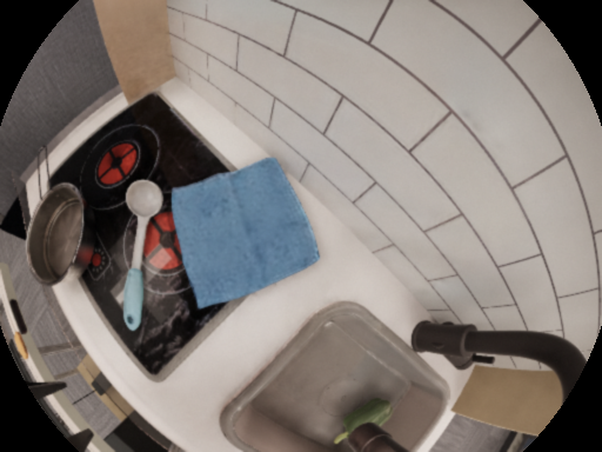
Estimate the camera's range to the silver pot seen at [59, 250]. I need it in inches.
approx. 4.8in
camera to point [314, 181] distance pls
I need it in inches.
approx. 7.7in
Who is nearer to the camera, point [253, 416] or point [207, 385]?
point [207, 385]
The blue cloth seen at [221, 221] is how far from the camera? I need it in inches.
approx. 6.8in
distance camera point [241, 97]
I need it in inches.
approx. 6.8in
